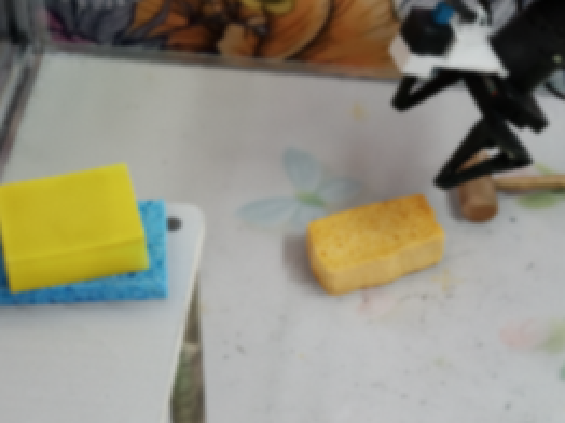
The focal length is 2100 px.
Input: please estimate depth for the surface at column 400, row 178
(in cm) Reply in plain English.
Output: Looks like 188 centimetres.
Input: please estimate depth for the surface at column 451, row 238
(in cm) Reply in plain English.
Output: Looks like 182 centimetres.
Input: please estimate depth for the wooden mallet at pixel column 475, row 193
(in cm) Reply in plain English.
Output: Looks like 182 centimetres.
Input: please estimate depth for the surface at column 218, row 134
(in cm) Reply in plain English.
Output: Looks like 193 centimetres.
